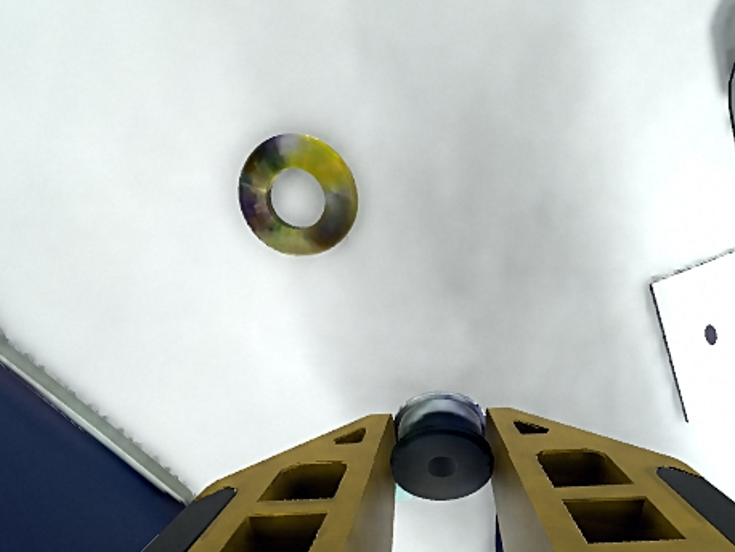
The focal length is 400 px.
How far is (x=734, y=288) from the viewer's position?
4.55 inches

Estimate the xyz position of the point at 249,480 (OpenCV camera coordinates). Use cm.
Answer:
(-1.8, 3.2, 6.5)

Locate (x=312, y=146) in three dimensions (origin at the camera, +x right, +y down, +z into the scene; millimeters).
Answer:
(-14, -37, 119)

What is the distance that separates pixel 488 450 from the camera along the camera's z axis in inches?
3.05

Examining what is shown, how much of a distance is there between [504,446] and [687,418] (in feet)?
0.39

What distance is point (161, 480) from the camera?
16.7 cm

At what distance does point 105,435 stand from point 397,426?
0.13 metres

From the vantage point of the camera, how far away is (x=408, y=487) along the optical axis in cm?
8.5

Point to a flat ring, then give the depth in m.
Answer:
[336,220], 0.125 m

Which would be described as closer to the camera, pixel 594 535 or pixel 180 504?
pixel 594 535

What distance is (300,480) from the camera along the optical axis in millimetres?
70

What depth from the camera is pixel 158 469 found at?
169 mm

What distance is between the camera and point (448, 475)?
8.2 centimetres

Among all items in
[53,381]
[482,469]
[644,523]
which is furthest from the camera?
[53,381]

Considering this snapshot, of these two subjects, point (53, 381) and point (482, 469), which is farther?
point (53, 381)

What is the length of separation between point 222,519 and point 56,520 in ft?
0.57

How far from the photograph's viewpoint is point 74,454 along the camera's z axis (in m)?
0.17
